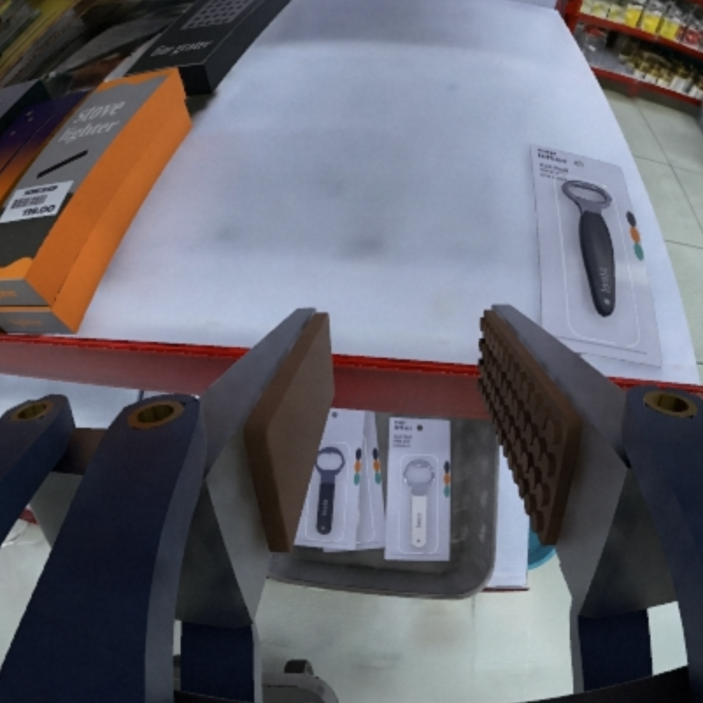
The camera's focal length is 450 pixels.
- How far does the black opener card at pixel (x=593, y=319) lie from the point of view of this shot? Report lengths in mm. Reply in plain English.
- The black opener card at pixel (x=593, y=319) sits 205 mm from the camera.
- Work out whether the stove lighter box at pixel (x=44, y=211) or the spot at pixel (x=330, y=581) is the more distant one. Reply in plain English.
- Of the two, the stove lighter box at pixel (x=44, y=211) and the spot at pixel (x=330, y=581), the farther is the spot at pixel (x=330, y=581).
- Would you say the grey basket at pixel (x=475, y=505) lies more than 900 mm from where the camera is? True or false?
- false
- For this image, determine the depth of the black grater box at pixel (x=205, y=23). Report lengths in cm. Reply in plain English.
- The black grater box at pixel (x=205, y=23) lies at roughly 33.5 cm from the camera.
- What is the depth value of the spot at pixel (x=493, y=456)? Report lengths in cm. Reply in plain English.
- Measured from the camera, the spot at pixel (x=493, y=456) is 42.6 cm away.
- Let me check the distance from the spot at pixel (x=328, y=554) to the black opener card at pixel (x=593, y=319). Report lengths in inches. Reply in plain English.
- Measured point to point, the spot at pixel (x=328, y=554) and the black opener card at pixel (x=593, y=319) are 14.5 in apart.
